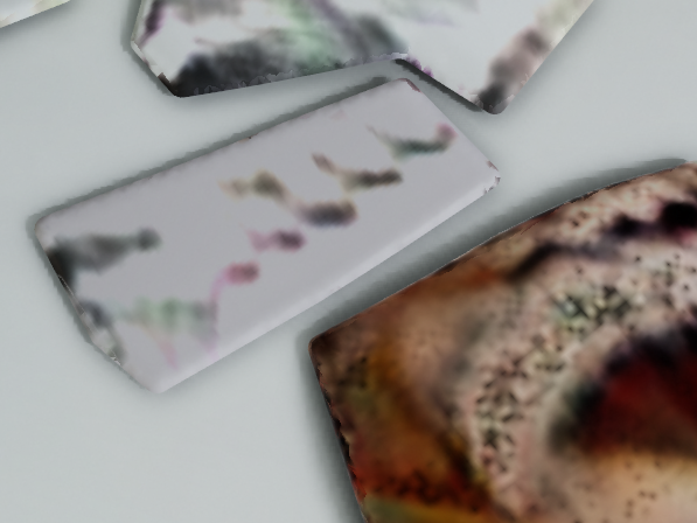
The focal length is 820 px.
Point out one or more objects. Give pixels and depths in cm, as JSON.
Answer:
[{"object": "rectangular packet", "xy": [390, 150], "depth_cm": 26.0}]

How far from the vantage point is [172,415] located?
246 mm

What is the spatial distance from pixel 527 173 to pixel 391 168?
4.6 centimetres

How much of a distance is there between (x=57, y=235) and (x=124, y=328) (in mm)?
35

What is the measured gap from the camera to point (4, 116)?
0.26 metres

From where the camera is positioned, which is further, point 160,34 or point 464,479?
point 160,34

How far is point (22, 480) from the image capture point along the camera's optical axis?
0.785 ft

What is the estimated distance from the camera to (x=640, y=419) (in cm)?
22.4

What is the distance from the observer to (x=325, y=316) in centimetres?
25.5

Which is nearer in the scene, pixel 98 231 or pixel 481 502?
pixel 481 502

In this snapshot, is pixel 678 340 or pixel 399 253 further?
pixel 399 253

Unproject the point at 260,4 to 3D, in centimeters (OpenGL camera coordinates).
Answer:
(-2.8, 8.2, -26.5)

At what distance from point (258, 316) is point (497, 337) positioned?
0.235 feet

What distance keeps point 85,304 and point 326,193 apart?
0.264 ft

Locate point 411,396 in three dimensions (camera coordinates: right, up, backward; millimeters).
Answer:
(18, -38, -232)

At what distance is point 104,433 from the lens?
0.24 m

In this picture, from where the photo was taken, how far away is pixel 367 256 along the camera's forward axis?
254 mm

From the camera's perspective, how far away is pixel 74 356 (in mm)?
248
